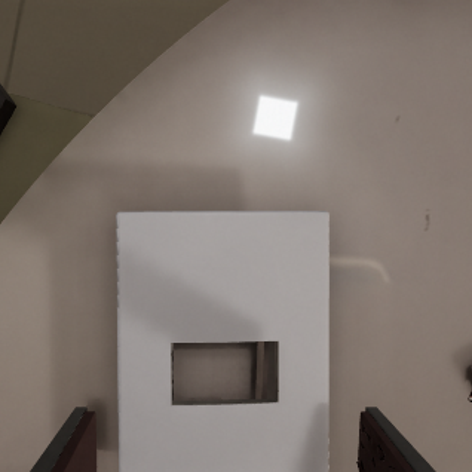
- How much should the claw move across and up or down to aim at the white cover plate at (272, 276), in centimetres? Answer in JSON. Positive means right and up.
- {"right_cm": 1.9, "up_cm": 4.4}
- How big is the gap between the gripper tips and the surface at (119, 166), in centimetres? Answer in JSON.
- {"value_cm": 11.9}
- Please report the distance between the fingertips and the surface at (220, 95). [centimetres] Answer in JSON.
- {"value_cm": 13.8}
